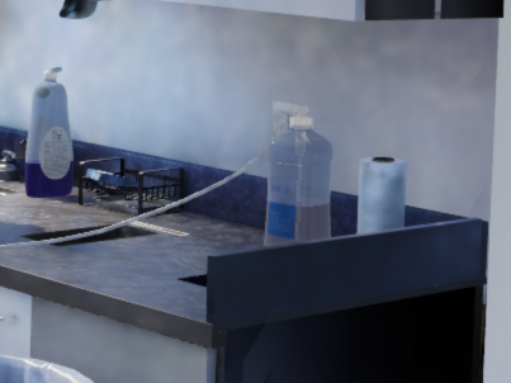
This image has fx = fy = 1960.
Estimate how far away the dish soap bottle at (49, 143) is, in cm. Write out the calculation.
Real span ≈ 24.5 cm
Opposite edges: (49, 80), (49, 197)
Span in pixels = 197 - 80 = 117 px
Distance from the camera = focal length * real span / span in pixels = 1960 * 24.5 / 117 = 410.4 cm
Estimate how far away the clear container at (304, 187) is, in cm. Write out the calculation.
Real span ≈ 11.6 cm
Opposite edges: (267, 186), (330, 188)
Span in pixels = sqrt((330 - 267)^2 + (188 - 186)^2) = 63 px
Distance from the camera = focal length * real span / span in pixels = 1960 * 11.6 / 63 = 360.9 cm
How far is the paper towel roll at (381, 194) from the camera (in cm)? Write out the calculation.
Real span ≈ 8.1 cm
Opposite edges: (359, 194), (405, 196)
Span in pixels = sqrt((405 - 359)^2 + (196 - 194)^2) = 46 px
Distance from the camera = focal length * real span / span in pixels = 1960 * 8.1 / 46 = 345.1 cm
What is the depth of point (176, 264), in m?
3.430
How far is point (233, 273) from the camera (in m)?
2.994
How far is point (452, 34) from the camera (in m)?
3.426
